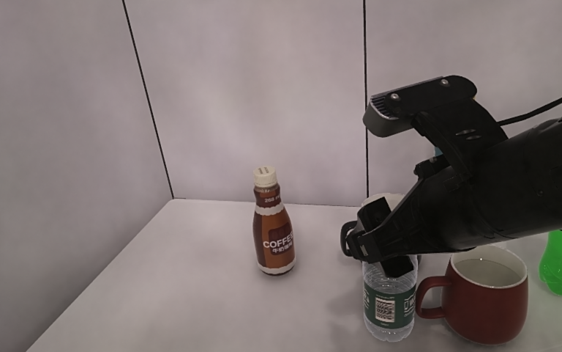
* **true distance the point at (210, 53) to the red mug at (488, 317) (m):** 0.563
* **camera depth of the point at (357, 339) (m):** 0.502
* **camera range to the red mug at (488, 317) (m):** 0.447
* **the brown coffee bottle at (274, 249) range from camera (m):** 0.591
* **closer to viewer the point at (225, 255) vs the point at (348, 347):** point at (348, 347)
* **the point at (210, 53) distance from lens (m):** 0.706
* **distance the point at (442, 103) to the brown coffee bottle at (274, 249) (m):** 0.373
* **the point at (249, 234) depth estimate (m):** 0.726
